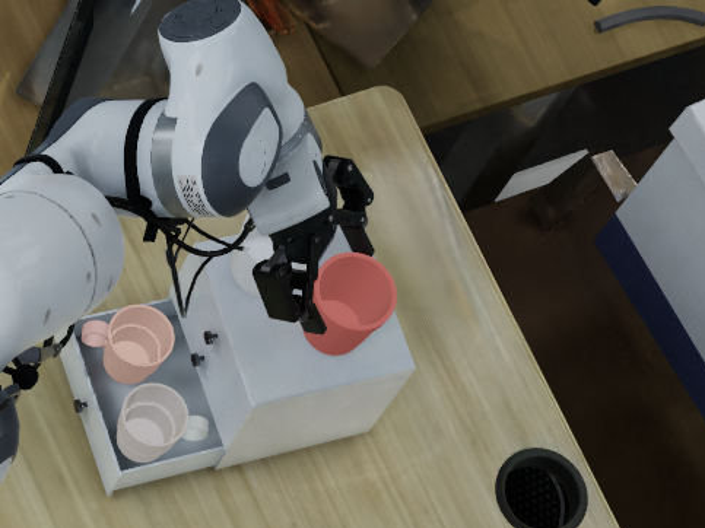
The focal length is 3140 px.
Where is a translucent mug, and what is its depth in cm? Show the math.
Pixel: (152, 425)
Edges: (117, 435), (186, 406)
Size in pixels = √((186 - 117)² + (435 - 406)²) = 75 px
Physical size ≈ 6.9 cm
Distance from the camera = focal length × physical size / size in pixels = 3140 × 6.9 / 75 = 288.9 cm
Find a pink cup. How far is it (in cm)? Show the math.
Pixel: (145, 334)
Edges: (103, 359), (163, 313)
Size in pixels = √((163 - 103)² + (359 - 313)²) = 76 px
Physical size ≈ 7.3 cm
Distance from the camera = focal length × physical size / size in pixels = 3140 × 7.3 / 76 = 301.6 cm
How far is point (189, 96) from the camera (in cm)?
250.7
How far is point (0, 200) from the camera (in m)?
2.286
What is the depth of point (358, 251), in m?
2.800
